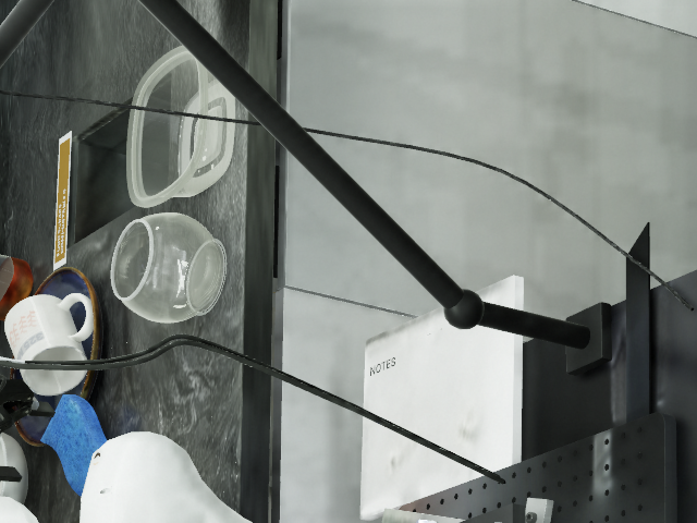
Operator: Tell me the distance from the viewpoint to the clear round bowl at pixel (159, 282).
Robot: 3.43 m.
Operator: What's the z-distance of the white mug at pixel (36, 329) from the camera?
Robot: 3.69 m.
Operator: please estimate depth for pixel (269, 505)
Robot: 3.47 m.
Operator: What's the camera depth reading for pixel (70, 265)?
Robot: 3.82 m.
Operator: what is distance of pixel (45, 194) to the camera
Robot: 3.92 m.
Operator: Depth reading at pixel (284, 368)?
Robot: 3.44 m.
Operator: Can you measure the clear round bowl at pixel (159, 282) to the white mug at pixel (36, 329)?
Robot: 0.31 m.
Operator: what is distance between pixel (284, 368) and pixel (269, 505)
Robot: 0.16 m.
